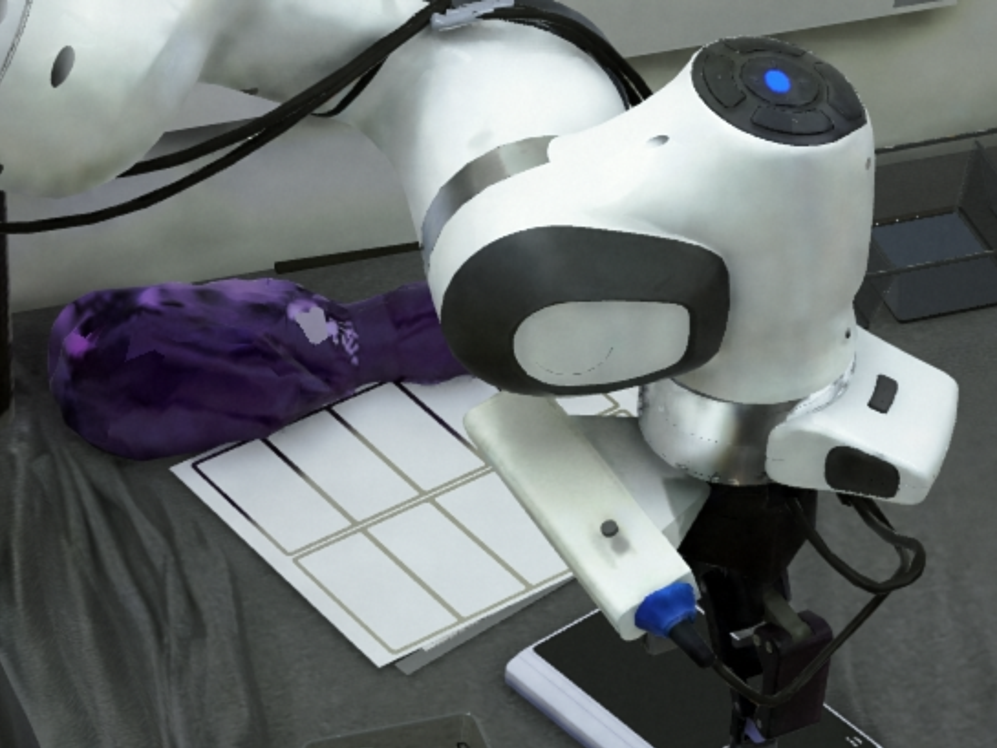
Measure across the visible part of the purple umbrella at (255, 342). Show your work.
Real span ≈ 10.3 cm
Endpoints: (248, 280), (267, 438)
Span in pixels = sqrt((267 - 248)^2 + (438 - 280)^2) = 159 px
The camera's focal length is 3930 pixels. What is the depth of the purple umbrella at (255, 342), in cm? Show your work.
Distance = focal length * real span / span in pixels = 3930 * 10.3 / 159 = 254.6 cm
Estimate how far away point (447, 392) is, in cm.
245.4
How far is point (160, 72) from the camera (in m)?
1.42
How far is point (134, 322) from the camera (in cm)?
236.8
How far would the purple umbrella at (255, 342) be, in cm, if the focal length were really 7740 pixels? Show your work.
Distance = focal length * real span / span in pixels = 7740 * 10.3 / 159 = 501.4 cm
